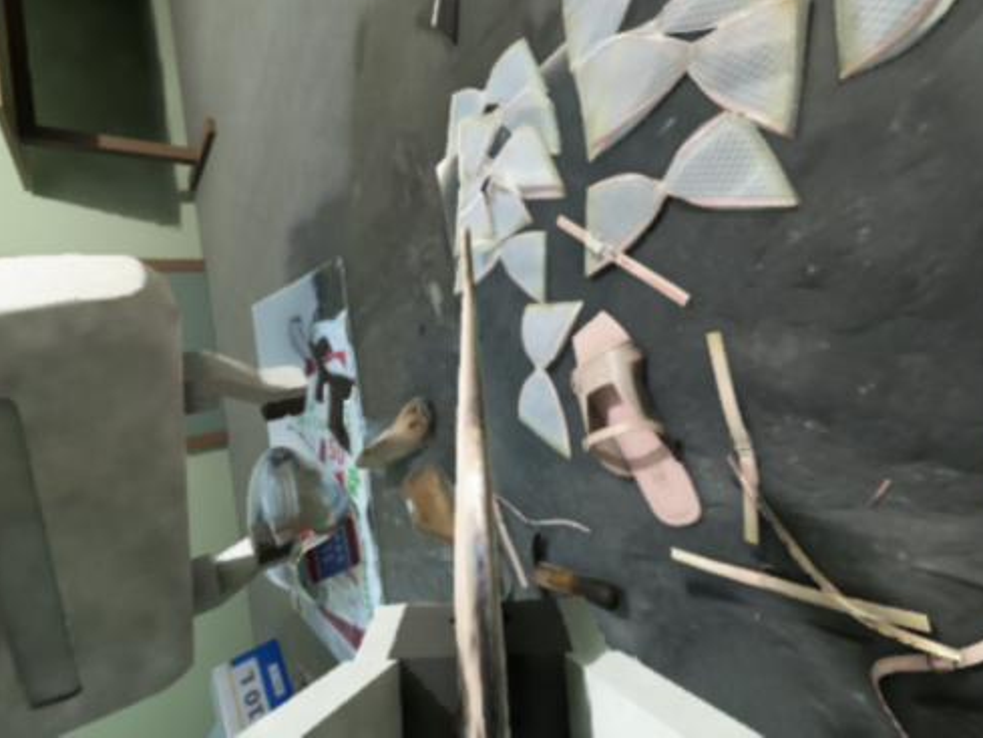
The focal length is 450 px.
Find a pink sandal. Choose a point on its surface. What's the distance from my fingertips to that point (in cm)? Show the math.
Where the fingertips would meet: at (483, 637), depth ~ 8.0 cm
Pink sandal: at (634, 441), depth ~ 52.5 cm
Ahead = object depth - fingertip depth = 52.5 - 8.0 = 44.5 cm
Right of the fingertips ~ 20.0 cm
Down from the fingertips ~ 7.0 cm
Total distance = sqrt(ahead**2 + right**2 + down**2) = sqrt(44.5**2 + 20.0**2 + 7.0**2) = 49.3 cm
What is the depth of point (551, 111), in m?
0.580
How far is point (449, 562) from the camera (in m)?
0.874
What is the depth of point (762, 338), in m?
0.420
